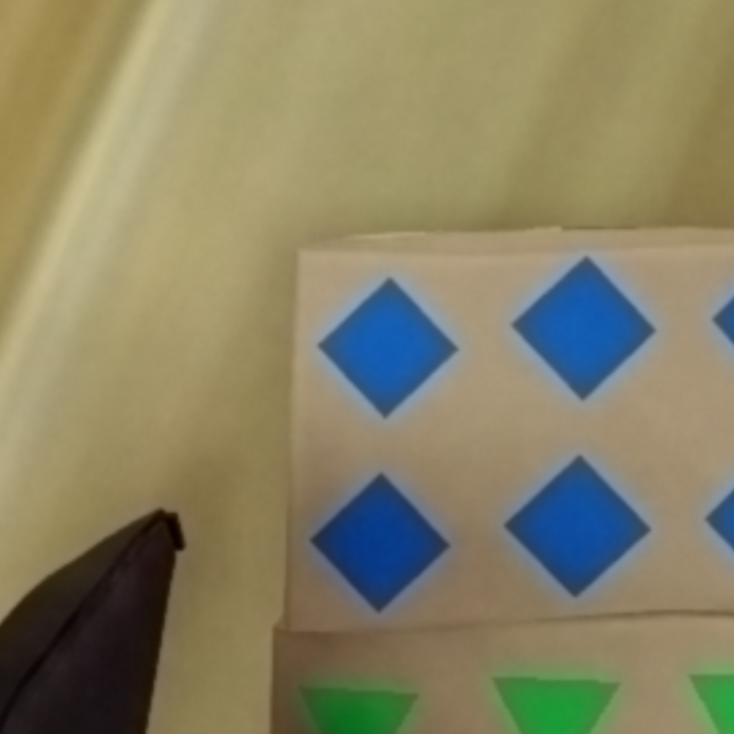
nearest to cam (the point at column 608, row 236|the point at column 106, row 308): The point at column 608, row 236.
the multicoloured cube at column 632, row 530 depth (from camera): 91 mm.
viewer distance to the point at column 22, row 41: 160 mm.
